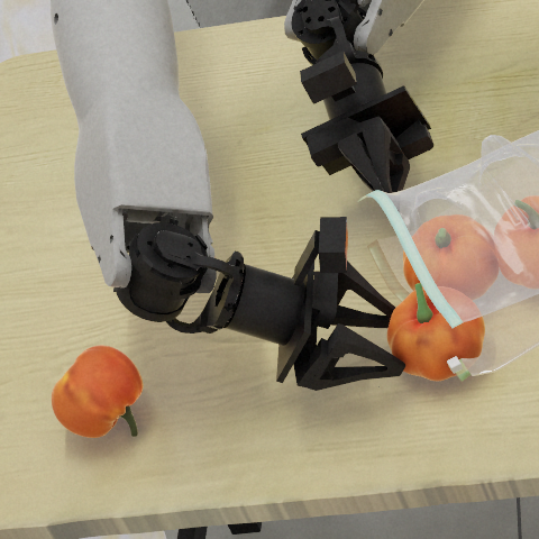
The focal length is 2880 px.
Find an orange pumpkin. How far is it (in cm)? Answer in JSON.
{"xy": [89, 405], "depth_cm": 247.5}
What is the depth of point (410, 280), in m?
2.49
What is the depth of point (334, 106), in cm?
256.7
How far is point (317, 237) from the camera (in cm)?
238.3
